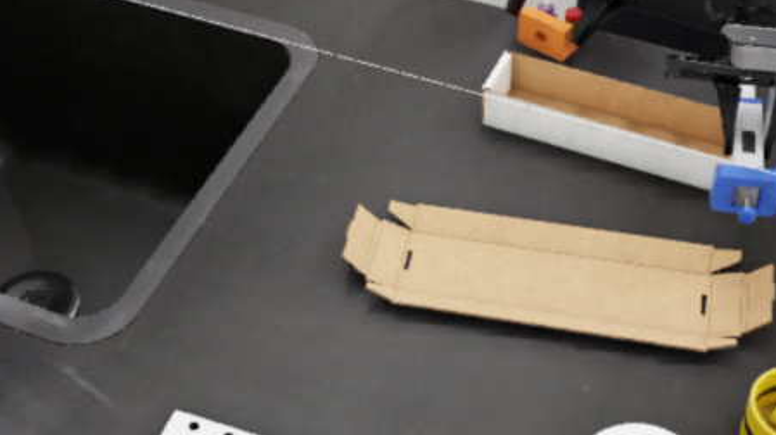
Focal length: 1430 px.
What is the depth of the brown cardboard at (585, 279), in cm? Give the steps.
Actual span ≈ 39.2 cm
Edges: (345, 242), (772, 309)
Span in pixels = √((772 − 345)² + (309 − 242)²) = 432 px
Distance from the camera = focal length × actual span ÷ span in pixels = 1430 × 39.2 ÷ 432 = 129.8 cm
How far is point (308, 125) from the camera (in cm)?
150.7
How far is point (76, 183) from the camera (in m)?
1.901
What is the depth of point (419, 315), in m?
1.319
